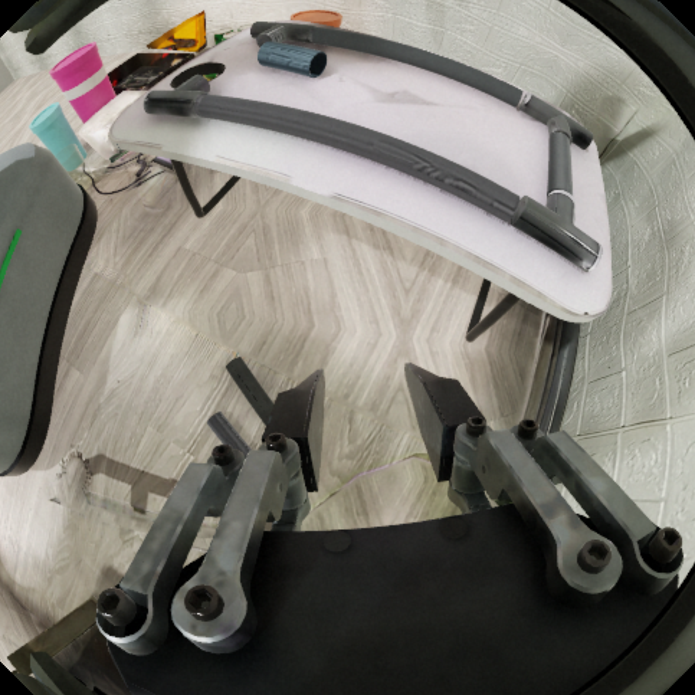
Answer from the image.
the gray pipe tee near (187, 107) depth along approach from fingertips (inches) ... 7.2
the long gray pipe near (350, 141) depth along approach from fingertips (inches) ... 5.9
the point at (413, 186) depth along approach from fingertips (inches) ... 6.0
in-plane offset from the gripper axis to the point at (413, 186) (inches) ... right 2.0, up 4.0
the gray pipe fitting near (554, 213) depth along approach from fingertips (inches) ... 4.5
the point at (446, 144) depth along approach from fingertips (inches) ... 7.6
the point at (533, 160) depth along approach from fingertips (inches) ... 8.0
